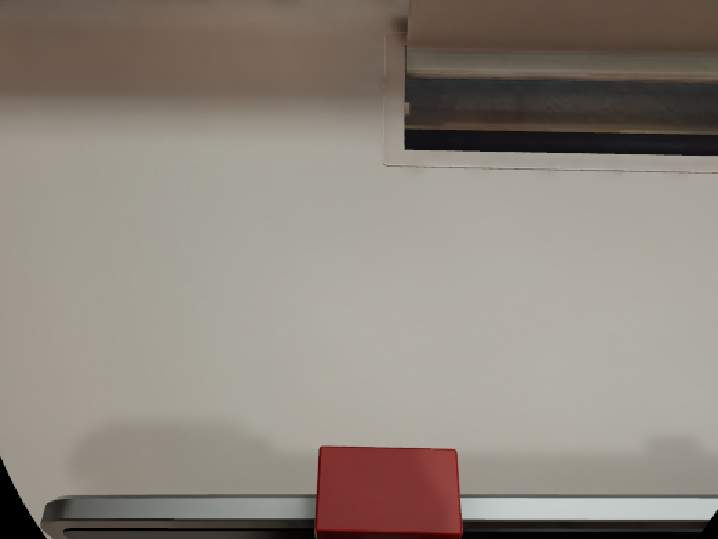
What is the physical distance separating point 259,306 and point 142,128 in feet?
0.52

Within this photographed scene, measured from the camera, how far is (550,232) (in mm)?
419

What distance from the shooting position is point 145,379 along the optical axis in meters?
0.38

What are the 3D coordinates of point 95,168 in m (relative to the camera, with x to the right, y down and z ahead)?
(-0.171, -0.065, 0.445)

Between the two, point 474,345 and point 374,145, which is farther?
point 374,145

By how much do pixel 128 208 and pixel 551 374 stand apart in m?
0.28

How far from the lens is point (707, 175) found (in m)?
0.44

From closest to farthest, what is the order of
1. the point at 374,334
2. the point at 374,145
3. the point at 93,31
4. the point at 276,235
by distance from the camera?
the point at 374,334 < the point at 276,235 < the point at 374,145 < the point at 93,31

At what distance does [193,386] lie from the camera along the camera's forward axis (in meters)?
0.38

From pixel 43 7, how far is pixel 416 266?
35.0 cm

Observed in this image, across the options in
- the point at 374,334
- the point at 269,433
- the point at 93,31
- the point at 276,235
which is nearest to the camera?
the point at 269,433

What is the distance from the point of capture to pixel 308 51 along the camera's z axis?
0.49 m

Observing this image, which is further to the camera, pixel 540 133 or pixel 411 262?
pixel 540 133

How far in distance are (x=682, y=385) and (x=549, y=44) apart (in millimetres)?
253

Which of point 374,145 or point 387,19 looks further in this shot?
point 387,19

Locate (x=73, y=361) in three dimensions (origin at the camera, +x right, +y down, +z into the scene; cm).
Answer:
(-16.1, 5.2, 38.2)

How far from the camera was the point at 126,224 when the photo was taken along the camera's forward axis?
425 mm

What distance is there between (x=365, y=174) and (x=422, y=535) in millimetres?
349

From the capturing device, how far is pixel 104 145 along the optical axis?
1.489 ft

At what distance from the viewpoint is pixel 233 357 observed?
0.38 metres

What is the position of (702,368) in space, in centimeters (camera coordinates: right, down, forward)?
(19.1, 5.5, 37.6)

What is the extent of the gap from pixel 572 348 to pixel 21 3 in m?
0.47

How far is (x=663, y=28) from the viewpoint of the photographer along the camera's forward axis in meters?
0.47
